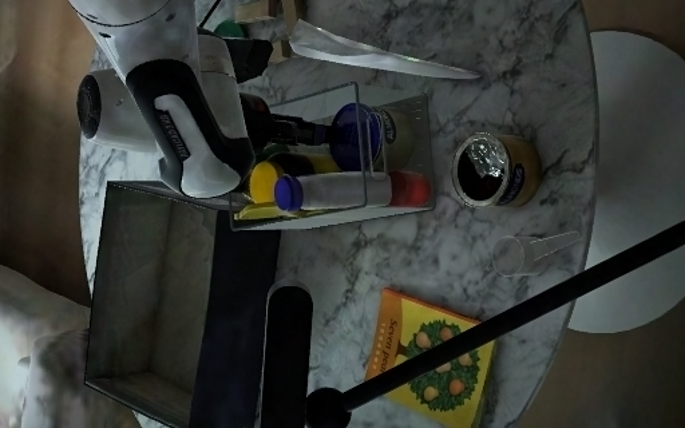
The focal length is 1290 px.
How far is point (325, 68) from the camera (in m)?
1.738
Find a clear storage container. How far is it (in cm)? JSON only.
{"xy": [384, 199], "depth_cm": 152.2}
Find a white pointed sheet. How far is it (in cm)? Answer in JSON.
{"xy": [329, 47], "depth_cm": 138.8}
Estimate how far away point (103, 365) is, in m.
1.956
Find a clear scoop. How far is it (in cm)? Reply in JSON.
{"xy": [535, 252], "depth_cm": 143.9}
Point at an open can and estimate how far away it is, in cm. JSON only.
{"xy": [518, 173], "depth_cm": 144.0}
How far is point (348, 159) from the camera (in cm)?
160.0
